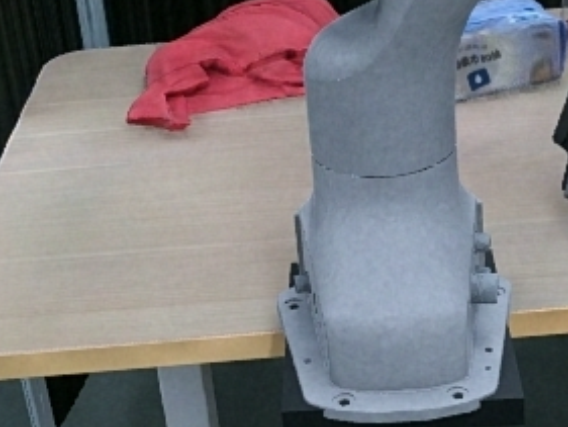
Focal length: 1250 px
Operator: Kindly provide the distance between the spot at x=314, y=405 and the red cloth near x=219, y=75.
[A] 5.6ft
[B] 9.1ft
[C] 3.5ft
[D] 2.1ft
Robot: [D]
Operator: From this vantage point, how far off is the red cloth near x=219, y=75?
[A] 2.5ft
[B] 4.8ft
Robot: [B]
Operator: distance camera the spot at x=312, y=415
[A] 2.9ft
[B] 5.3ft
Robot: [A]
